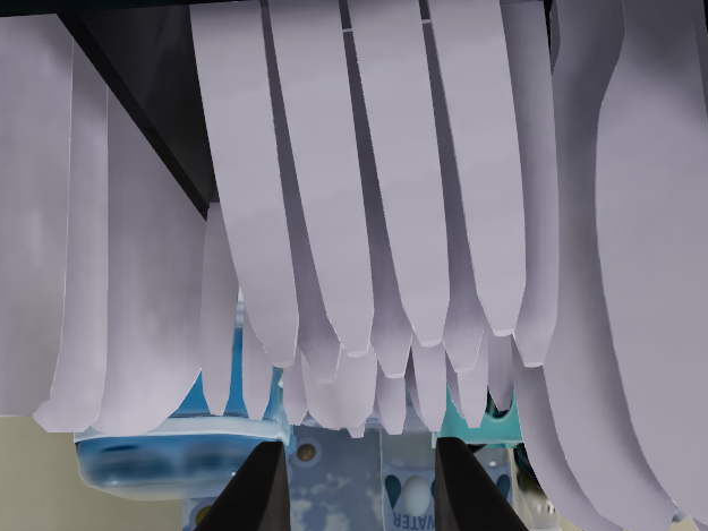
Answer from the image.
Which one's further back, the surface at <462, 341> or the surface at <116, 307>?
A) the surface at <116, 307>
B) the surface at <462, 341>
A)
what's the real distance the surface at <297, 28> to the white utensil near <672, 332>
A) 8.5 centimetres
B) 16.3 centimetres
A)
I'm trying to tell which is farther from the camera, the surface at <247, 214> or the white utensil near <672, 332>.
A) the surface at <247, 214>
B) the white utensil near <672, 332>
B)
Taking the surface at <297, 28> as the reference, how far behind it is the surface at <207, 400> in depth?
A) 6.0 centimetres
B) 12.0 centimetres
A)
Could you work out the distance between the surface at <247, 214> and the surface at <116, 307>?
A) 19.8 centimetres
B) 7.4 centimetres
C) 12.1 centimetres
B)
